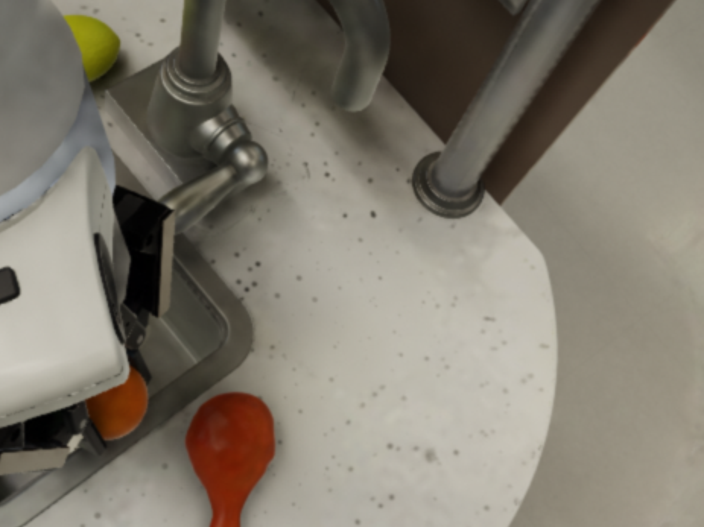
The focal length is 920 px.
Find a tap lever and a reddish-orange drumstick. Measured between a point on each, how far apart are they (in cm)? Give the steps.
Tap lever: pixel (242, 169), depth ≈ 48.9 cm
Reddish-orange drumstick: pixel (222, 438), depth ≈ 45.5 cm
Gap in the image plane ≈ 13.9 cm
Depth gap = 48.9 - 45.5 = 3.4 cm
Total distance = √(gap in the image plane² + depth gap²) = √(13.9² + 3.4²) = 14.3 cm
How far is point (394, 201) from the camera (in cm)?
55.1
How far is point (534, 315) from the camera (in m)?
0.540
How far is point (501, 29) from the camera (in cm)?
47.7
